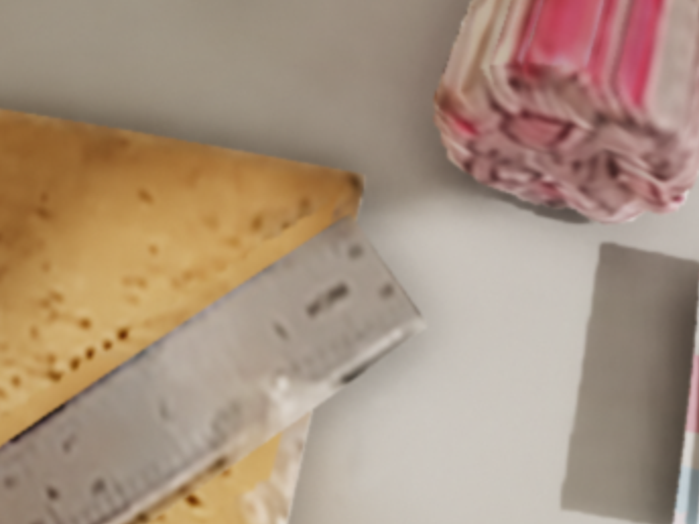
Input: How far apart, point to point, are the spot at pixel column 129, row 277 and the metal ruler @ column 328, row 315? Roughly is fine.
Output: about 4 cm
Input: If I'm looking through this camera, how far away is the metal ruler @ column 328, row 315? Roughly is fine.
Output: about 14 cm
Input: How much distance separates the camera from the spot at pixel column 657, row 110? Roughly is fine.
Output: about 12 cm
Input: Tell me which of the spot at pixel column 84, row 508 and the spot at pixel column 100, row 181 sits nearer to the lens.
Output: the spot at pixel column 84, row 508
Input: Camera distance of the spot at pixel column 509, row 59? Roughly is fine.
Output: about 12 cm
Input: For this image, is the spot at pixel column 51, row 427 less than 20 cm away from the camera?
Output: yes
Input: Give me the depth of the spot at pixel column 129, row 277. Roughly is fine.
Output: about 15 cm
